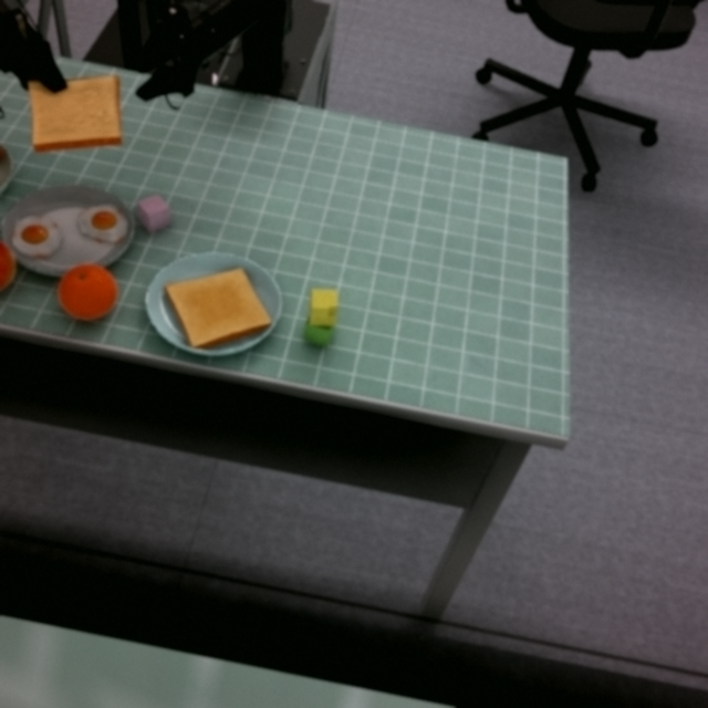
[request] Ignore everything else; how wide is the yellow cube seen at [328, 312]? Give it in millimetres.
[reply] 37 mm
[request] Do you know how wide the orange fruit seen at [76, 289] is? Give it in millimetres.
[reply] 72 mm
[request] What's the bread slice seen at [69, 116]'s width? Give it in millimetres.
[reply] 111 mm
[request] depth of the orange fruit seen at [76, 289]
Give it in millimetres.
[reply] 1086 mm
